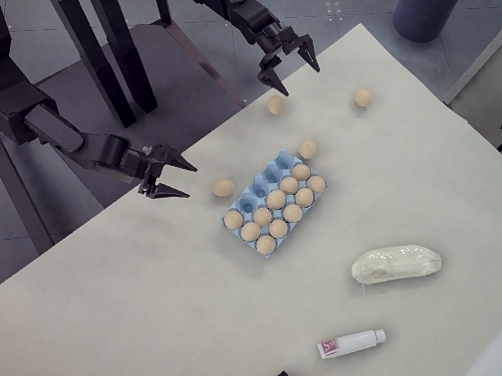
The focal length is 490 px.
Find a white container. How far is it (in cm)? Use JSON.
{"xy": [353, 339], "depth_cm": 105.0}
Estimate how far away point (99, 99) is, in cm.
178.7
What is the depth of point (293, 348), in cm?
106.2
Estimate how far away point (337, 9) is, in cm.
235.3
